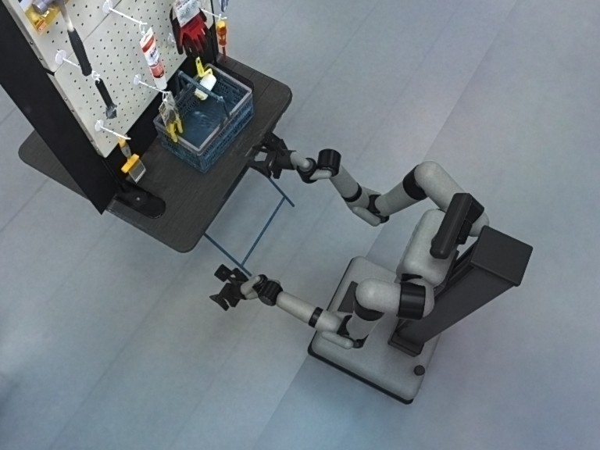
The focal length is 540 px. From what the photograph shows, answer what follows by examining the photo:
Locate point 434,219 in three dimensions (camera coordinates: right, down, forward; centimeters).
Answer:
(35.5, -1.5, 141.0)

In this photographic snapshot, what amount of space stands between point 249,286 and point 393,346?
785 millimetres

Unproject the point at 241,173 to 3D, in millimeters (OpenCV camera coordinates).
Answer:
(-208, -184, 1893)

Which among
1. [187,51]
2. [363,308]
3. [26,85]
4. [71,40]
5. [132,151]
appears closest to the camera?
[71,40]

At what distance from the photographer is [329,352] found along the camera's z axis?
2197 mm

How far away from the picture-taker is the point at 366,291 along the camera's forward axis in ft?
4.432

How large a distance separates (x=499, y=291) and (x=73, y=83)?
116.6 cm

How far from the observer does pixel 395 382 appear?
216.0 cm

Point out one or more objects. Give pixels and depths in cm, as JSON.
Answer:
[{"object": "yellow handled pliers", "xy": [172, 119], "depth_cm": 164.9}, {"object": "hammer", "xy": [37, 17], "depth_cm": 96.7}, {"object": "yellow paint roller", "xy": [208, 83], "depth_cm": 174.1}]

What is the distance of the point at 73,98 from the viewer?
1.328 metres

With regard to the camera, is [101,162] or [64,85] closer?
[64,85]

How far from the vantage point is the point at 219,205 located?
1844mm

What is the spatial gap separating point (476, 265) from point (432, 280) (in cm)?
13.3

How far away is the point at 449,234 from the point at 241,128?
97.4 centimetres

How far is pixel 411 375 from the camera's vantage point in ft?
7.125

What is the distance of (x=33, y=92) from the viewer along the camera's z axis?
4.091 ft

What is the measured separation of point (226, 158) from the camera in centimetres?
191.3

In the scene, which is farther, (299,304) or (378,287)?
(299,304)
